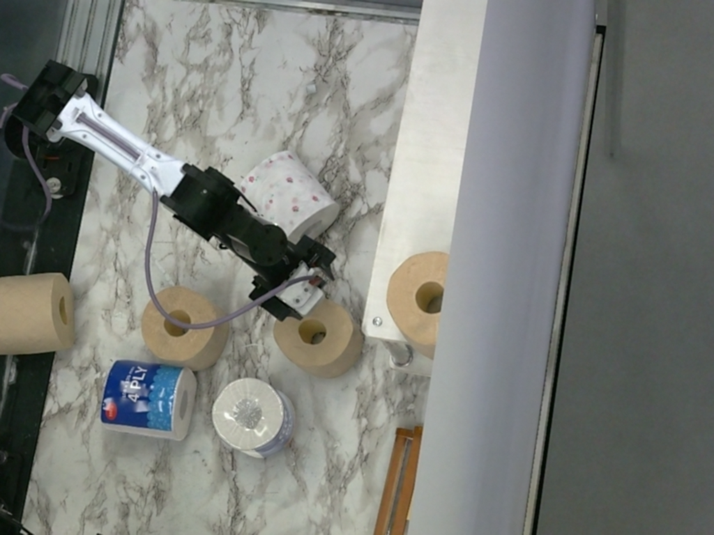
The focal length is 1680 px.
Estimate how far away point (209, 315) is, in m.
2.460
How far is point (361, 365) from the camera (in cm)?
252.0
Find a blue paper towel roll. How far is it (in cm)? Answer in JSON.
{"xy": [168, 406], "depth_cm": 244.2}
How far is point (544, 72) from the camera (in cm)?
182.6
